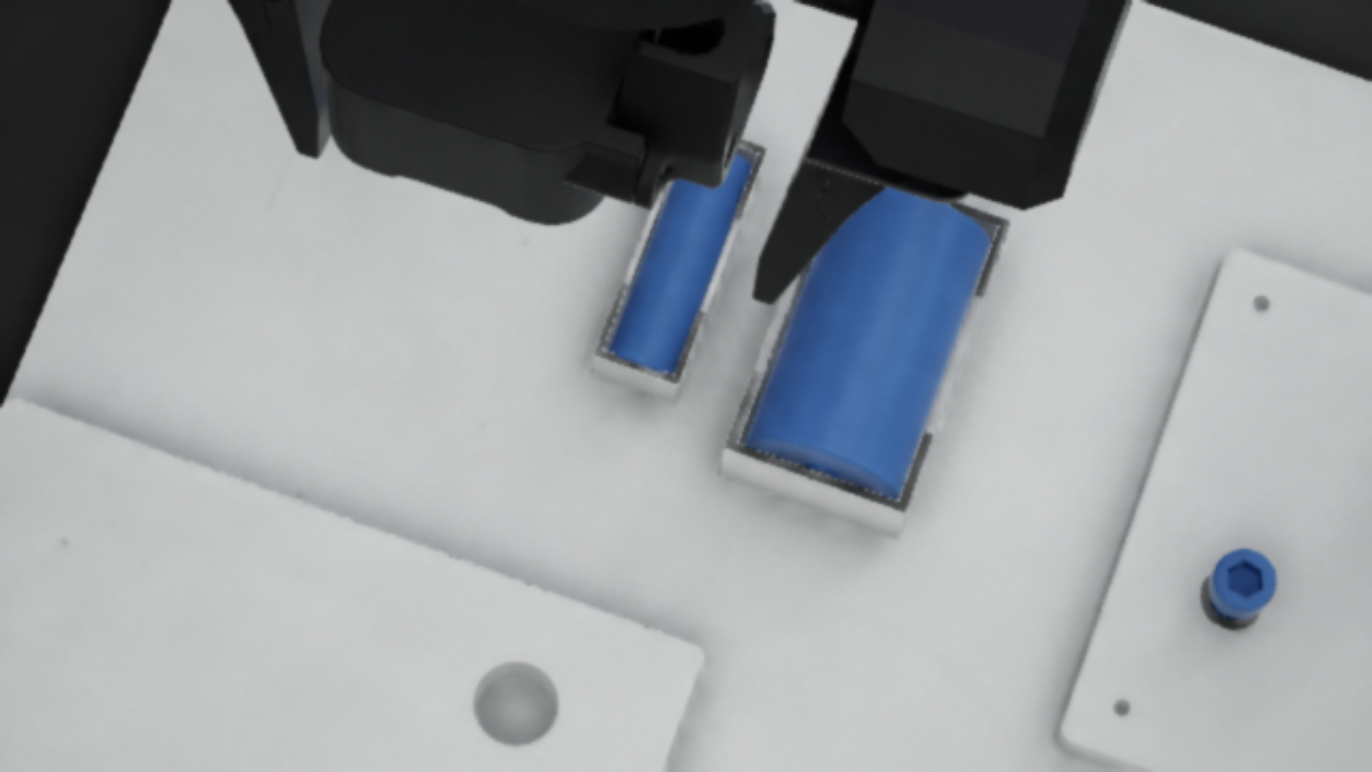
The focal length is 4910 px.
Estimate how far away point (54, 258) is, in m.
1.02
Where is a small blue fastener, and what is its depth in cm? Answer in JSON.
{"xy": [1246, 595], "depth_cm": 97.8}
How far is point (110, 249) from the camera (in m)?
1.01
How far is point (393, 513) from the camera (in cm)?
99.9
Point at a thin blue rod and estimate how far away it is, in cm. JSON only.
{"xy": [682, 286], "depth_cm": 99.9}
